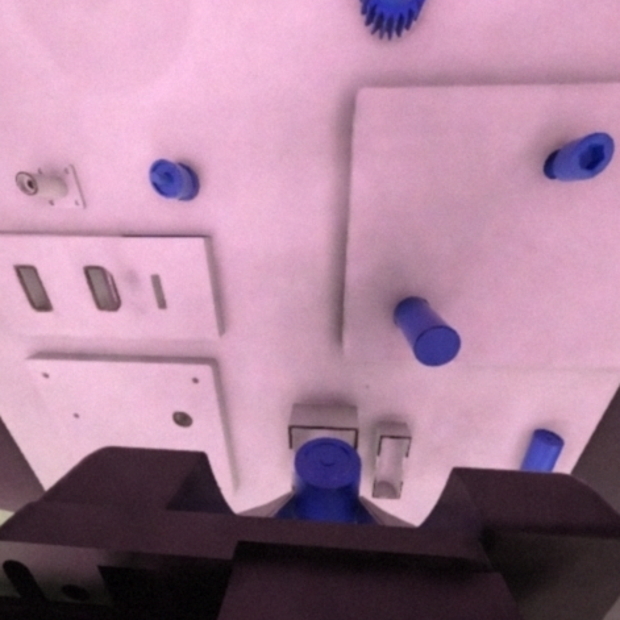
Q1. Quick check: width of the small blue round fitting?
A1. 0.014 metres

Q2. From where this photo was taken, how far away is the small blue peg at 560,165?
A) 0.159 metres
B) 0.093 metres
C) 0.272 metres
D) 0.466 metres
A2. B) 0.093 metres

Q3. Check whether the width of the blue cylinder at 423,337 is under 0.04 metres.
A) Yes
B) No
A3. A) Yes

